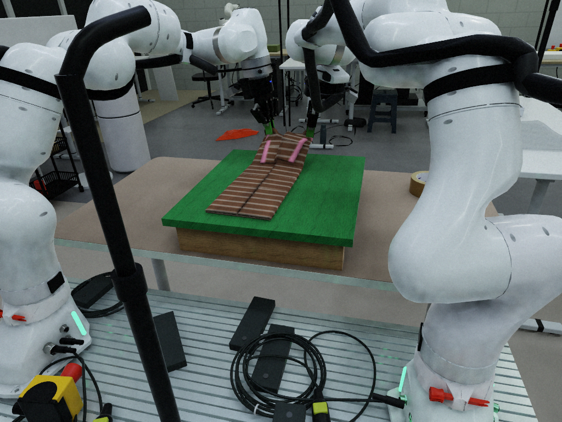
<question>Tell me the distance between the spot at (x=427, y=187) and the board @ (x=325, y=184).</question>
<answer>492 mm</answer>
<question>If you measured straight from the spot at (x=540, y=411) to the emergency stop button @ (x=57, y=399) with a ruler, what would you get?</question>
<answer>1691 mm</answer>
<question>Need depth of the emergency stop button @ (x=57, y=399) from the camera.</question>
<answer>627 mm</answer>
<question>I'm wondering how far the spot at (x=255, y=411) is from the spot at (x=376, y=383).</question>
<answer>244 mm</answer>
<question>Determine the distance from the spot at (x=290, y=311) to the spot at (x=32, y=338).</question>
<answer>544 mm</answer>
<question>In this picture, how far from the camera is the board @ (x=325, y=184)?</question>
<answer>985 mm</answer>
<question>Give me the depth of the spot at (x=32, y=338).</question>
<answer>730 mm</answer>
